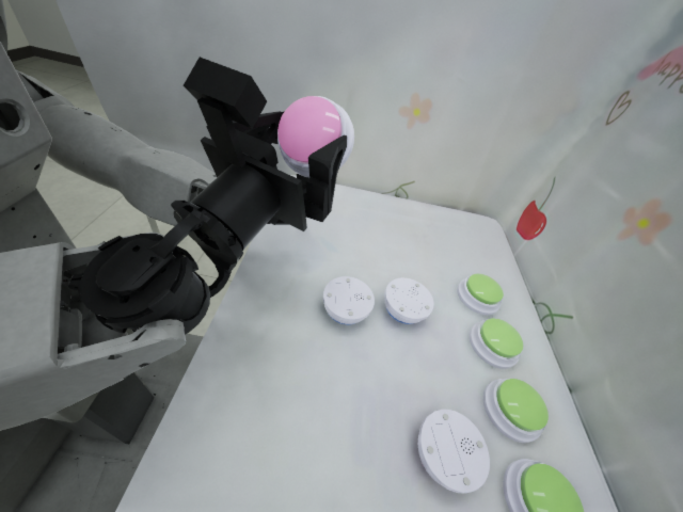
Can you estimate how far the spot at pixel (141, 131) is from the green button at (517, 410)? Say it as you would aloud.
=> one hundred two centimetres
Is the separation between the green button at (517, 410) and the camera under 20 centimetres? (Y/N)
=> N
Does the round button at (443, 431) or the spot at pixel (443, 65) sit farther from the camera?
=> the spot at pixel (443, 65)
Does the spot at pixel (338, 94) appear closer to the camera than the spot at pixel (141, 131) in this picture? (Y/N)
=> Y
Which of the two, the spot at pixel (569, 213) or the spot at pixel (191, 197), is further from the camera?
=> the spot at pixel (569, 213)
